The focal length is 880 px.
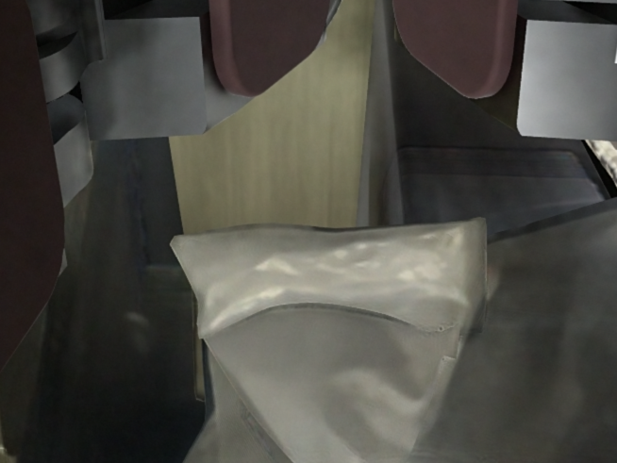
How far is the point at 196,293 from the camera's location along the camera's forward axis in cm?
40.4

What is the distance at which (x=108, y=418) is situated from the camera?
1.381 m

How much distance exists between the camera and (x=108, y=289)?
49.48 inches

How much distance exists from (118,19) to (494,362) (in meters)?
0.275

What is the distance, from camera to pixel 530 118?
107mm

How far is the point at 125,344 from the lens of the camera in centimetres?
130.7

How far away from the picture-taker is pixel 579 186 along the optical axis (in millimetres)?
545

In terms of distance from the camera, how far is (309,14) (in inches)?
4.90

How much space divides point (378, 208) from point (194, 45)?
63.6 centimetres

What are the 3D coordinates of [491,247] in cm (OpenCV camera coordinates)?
(8.9, 0.8, 42.6)

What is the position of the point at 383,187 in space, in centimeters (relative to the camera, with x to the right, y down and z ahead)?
(5.9, -3.5, 69.4)

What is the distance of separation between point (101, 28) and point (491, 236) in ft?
1.169

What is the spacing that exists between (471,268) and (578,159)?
0.258m

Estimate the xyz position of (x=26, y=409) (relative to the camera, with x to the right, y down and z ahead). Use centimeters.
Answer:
(-41.2, 26.0, 137.6)

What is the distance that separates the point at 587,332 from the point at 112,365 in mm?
1048

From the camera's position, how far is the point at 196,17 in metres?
0.102

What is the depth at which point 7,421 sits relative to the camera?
139.1 centimetres
